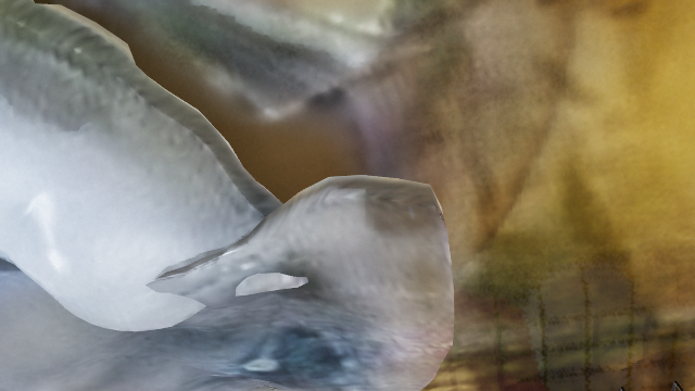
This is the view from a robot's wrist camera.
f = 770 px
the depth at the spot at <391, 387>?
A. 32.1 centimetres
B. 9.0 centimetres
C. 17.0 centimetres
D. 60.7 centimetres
C.
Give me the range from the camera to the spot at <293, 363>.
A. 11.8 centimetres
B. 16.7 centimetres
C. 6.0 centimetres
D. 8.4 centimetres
B.
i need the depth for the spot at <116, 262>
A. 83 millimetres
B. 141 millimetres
B.
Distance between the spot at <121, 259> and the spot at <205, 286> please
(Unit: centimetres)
1.6 centimetres
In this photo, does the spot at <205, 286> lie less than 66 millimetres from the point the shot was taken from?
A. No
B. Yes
A.
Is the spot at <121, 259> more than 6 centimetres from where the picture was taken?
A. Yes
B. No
A.
